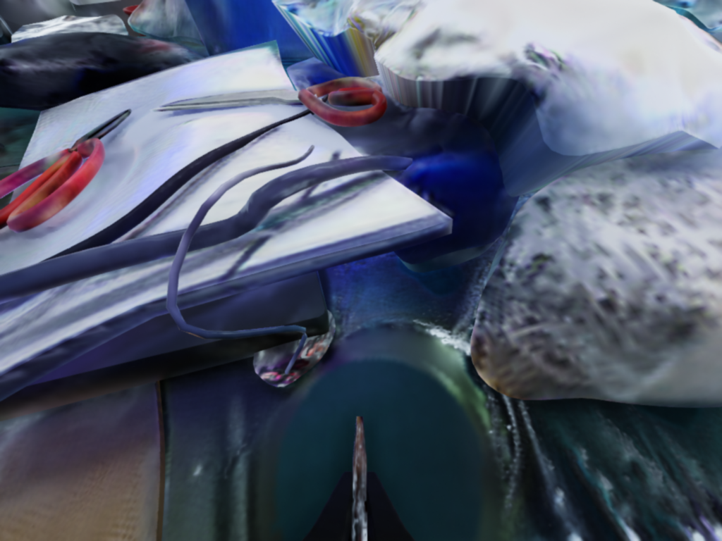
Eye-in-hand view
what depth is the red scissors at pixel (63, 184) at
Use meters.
Estimated at 0.14 m.
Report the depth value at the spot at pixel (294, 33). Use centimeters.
It's roughly 47 cm from the lens.
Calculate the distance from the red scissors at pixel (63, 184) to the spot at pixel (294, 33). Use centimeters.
Estimated: 51 cm.
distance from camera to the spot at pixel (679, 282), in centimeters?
Approximately 9 cm.
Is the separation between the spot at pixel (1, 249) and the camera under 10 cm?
no
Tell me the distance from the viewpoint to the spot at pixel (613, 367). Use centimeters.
It's 11 cm away.
